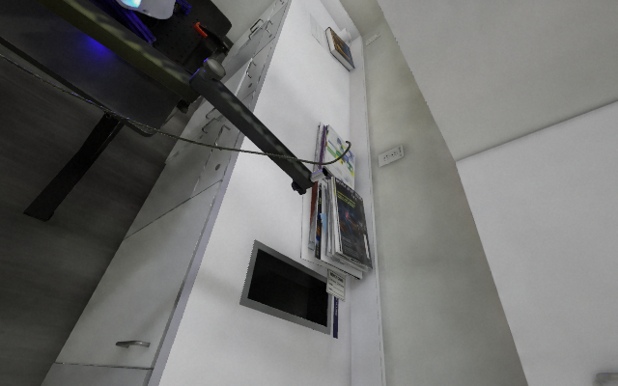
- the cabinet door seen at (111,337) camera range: 67.2 cm
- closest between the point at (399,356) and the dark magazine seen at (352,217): the point at (399,356)
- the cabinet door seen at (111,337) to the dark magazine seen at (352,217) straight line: 75.3 cm
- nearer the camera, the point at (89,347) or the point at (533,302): the point at (533,302)
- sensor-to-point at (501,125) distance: 54.2 cm
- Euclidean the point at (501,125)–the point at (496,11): 20.6 cm
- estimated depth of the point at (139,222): 110.8 cm
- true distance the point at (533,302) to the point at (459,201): 55.2 cm
